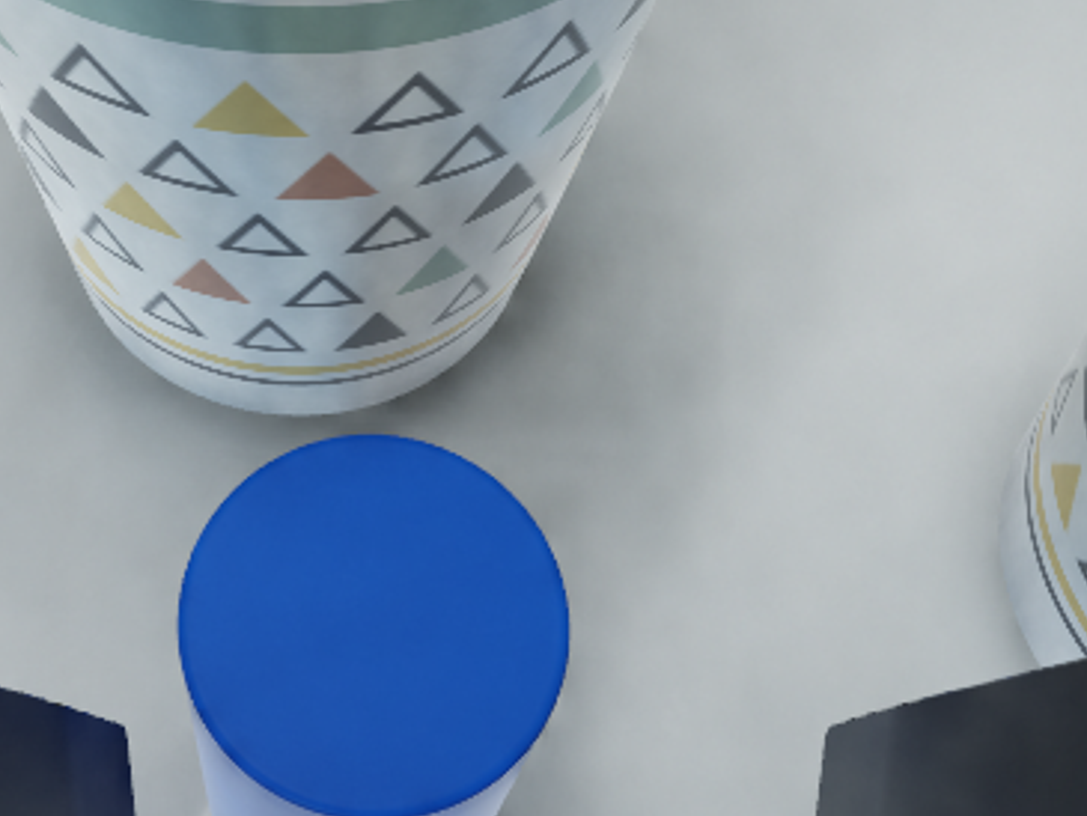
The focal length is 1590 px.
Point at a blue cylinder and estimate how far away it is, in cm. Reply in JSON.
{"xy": [436, 644], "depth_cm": 11.8}
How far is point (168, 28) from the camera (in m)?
0.11
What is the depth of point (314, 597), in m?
0.12
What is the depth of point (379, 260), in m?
0.15
